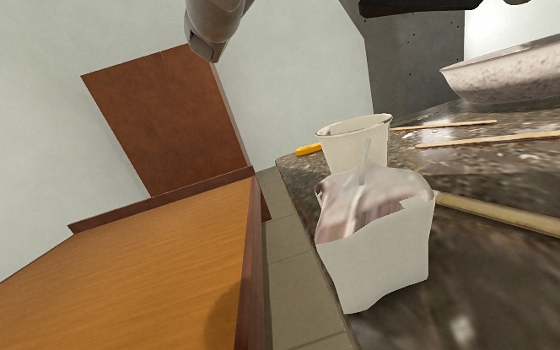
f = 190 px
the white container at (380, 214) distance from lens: 0.06 metres
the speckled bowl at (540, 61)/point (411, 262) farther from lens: The speckled bowl at (540, 61)
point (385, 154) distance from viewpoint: 0.14 metres
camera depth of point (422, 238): 0.07 metres
